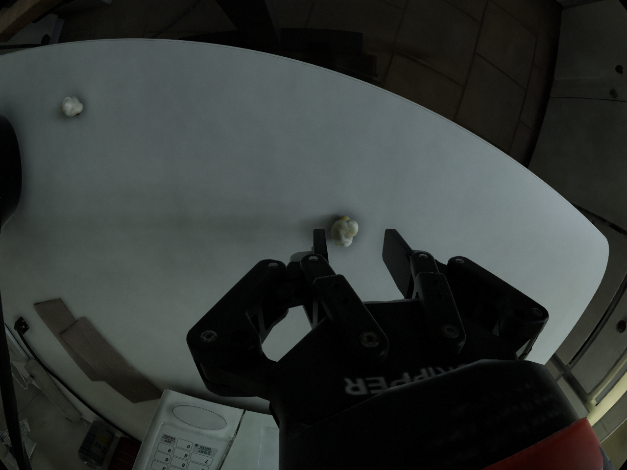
### For my depth test, please say which of the white power strip at column 64, row 403 and the flat brown rectangle at column 107, row 357 is the farther object.
the white power strip

### In this picture, how far from the camera is the black power cord at column 46, row 368? Answer in cm. Roughly is fine.
29 centimetres

### What's the range from the camera to the surface at column 114, row 74? Answer in cm. Roughly is fine.
14 centimetres

### What's the distance to the surface at column 403, row 288 from the camera position? Answer in cm. Roughly is fine.
13 centimetres

### distance from camera to the surface at column 34, row 182? Answer in cm. Roughly is fine.
17 centimetres

### Which is further off, the surface at column 241, row 348 or the surface at column 87, row 203?
the surface at column 87, row 203

